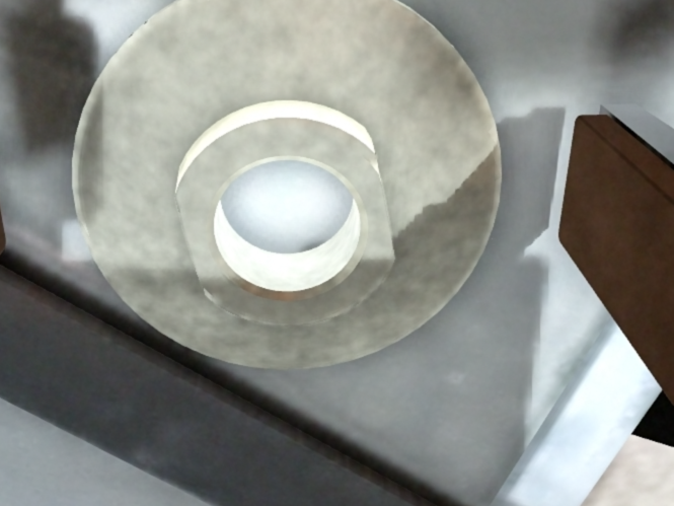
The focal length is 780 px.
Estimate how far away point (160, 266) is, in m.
0.096
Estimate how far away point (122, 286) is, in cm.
9.9
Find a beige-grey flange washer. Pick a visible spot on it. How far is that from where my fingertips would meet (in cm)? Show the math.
Where the fingertips would meet: pixel (280, 181), depth ~ 8.6 cm
Beige-grey flange washer: pixel (353, 85), depth ~ 8.6 cm
Forward = object depth - fingertip depth = 8.6 - 8.6 = 0.0 cm
Right of the fingertips ~ 0.8 cm
Down from the fingertips ~ -1.1 cm
Total distance = sqrt(forward**2 + right**2 + down**2) = sqrt(0.0**2 + 0.8**2 + (-1.1)**2) = 1.4 cm
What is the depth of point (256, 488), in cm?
11.6
